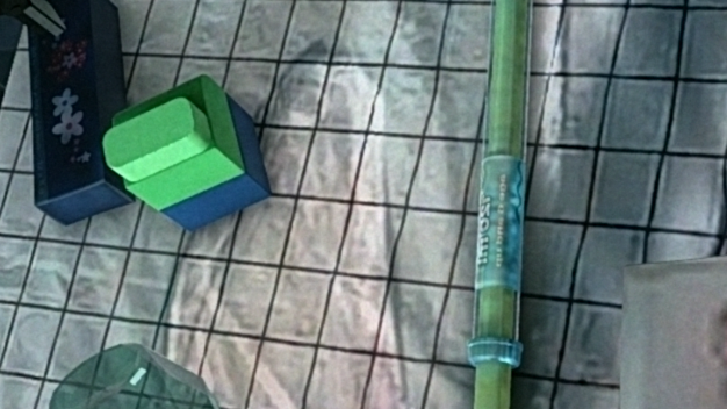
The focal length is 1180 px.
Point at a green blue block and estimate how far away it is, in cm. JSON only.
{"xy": [196, 156], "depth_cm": 69.7}
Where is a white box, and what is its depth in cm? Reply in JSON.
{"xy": [705, 345], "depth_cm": 42.7}
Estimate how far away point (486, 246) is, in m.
0.68
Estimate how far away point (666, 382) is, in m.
0.43
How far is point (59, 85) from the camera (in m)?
0.80
